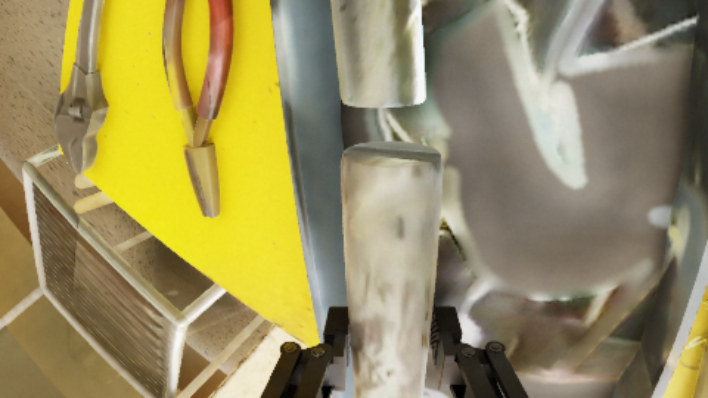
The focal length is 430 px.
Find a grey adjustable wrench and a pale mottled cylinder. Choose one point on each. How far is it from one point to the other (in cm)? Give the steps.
Grey adjustable wrench: pixel (77, 118), depth: about 31.4 cm
Pale mottled cylinder: pixel (376, 221), depth: about 13.0 cm
Difference in the image plane: about 28.2 cm
Depth difference = 31.4 - 13.0 = 18.4 cm
Distance = sqrt(difference in the image plane^2 + depth difference^2) = sqrt(28.2^2 + 18.4^2) = 33.7 cm
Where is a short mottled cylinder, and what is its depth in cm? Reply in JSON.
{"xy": [390, 72], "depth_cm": 12.8}
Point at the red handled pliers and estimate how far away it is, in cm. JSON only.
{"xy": [207, 195], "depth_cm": 29.8}
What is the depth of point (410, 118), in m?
0.167
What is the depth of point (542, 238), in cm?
17.4
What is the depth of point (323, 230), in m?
0.184
